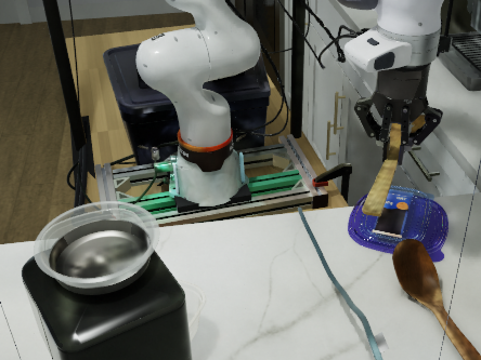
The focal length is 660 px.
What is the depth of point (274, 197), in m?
1.53
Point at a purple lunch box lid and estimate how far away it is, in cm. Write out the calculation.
Pixel: (441, 227)
Opposite edges: (427, 230), (447, 234)
Size in the image = sqrt((447 - 427)**2 + (234 - 230)**2) = 20 px
Real size ~ 3.5 cm
Depth = focal length * real size / size in the image = 660 * 3.5 / 20 = 115.5 cm
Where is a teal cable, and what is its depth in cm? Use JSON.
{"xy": [377, 342], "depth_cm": 69.1}
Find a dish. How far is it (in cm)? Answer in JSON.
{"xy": [85, 240], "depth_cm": 74.2}
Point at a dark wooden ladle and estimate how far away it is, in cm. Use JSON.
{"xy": [413, 265], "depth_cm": 105.2}
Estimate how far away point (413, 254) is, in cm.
105.1
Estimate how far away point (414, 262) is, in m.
1.05
